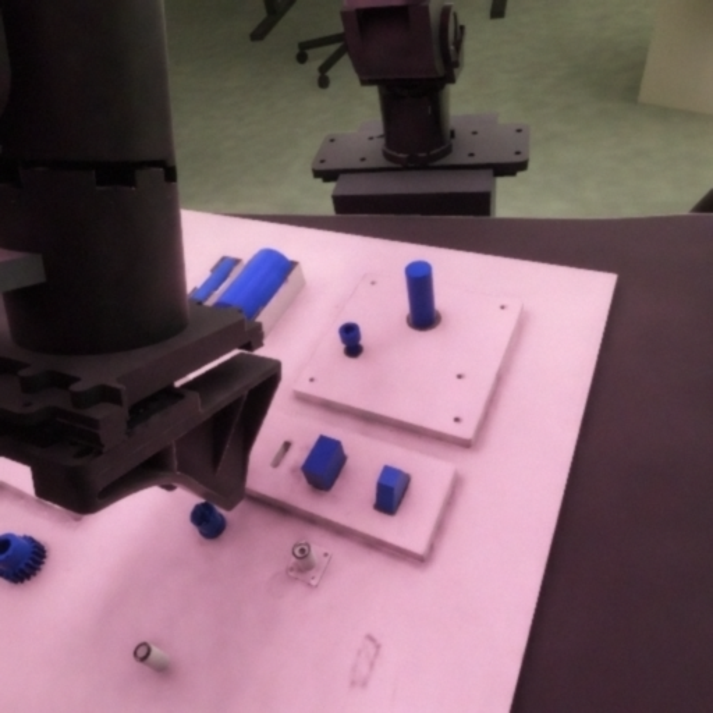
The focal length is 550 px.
Query: Given the large blue cylinder @ (266, 269) and the small blue gear @ (14, 554), return the one farther from the camera.
Result: the large blue cylinder
Query: Could you estimate how far the thin blue rod @ (223, 276) is from the camera?
Result: 16 inches
Query: Which has the lower depth value, the spot at pixel (60, 340) or the small blue block @ (329, 461)?
Result: the spot at pixel (60, 340)
Query: What distance separates the thin blue rod @ (223, 276) from the large blue cylinder @ (266, 269)?
Result: 2 inches
Query: How far off is the spot at pixel (468, 392) from whoever took this picture?
Result: 12 inches
